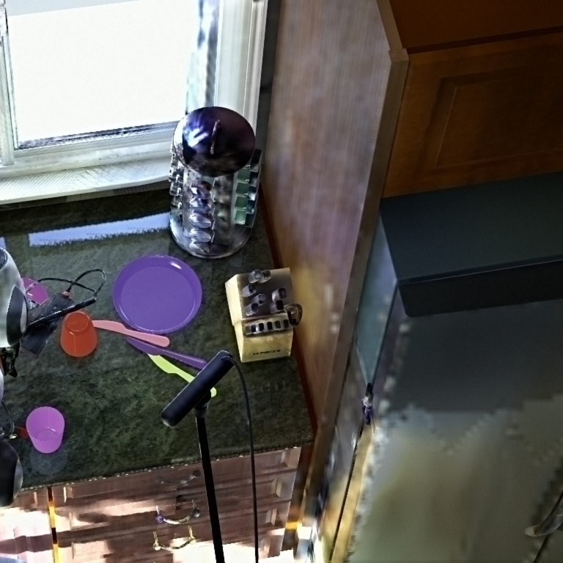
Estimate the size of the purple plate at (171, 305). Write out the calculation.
True size ≈ 18.2 cm
Edge pixels: (127, 324), (186, 264)
Size in the image = √((186 − 127)² + (324 − 264)²) = 84 px
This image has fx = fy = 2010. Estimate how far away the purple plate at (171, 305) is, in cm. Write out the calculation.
Depth = focal length × true size ÷ size in the image = 2010 × 18.2 ÷ 84 = 435.5 cm
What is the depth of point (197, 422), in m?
3.644
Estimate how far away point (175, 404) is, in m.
3.534
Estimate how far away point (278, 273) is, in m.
3.980
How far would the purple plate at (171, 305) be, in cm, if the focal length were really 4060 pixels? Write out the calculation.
Depth = focal length × true size ÷ size in the image = 4060 × 18.2 ÷ 84 = 879.7 cm
